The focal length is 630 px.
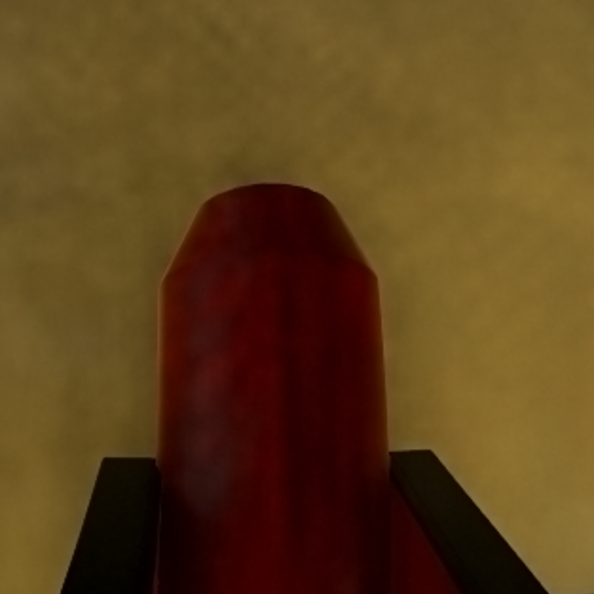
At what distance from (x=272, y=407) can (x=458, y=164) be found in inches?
3.22

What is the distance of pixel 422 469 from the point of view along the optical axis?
0.063 m

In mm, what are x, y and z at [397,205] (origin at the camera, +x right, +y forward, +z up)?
(19, 114, 17)

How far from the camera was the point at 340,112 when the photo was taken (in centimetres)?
11.9

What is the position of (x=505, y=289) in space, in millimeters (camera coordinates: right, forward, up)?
(39, 113, 2)

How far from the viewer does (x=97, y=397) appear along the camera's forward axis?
3.78 inches

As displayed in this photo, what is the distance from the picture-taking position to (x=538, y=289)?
11.4 centimetres

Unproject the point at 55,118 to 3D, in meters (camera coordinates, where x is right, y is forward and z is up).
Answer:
(-0.045, 0.111, 0.035)

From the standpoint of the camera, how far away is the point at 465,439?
4.05 inches

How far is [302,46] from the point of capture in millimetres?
124

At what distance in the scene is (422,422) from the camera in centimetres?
10.3

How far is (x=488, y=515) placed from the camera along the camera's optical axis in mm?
99

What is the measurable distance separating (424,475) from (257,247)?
2.8 centimetres

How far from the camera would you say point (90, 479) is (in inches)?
3.61

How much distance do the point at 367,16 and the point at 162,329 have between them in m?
0.097
